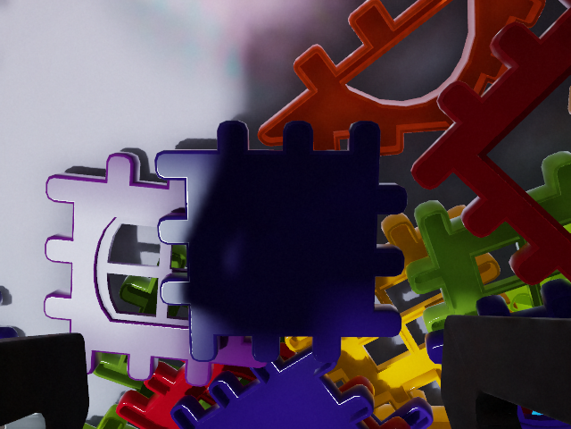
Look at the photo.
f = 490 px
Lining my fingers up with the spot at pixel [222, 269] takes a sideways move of 1 cm to the left.
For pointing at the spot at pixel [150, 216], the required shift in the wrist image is up.
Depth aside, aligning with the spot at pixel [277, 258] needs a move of 0 cm to the right and 1 cm up.
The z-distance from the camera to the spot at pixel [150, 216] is 11 cm.
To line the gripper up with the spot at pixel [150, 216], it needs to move 3 cm to the left.
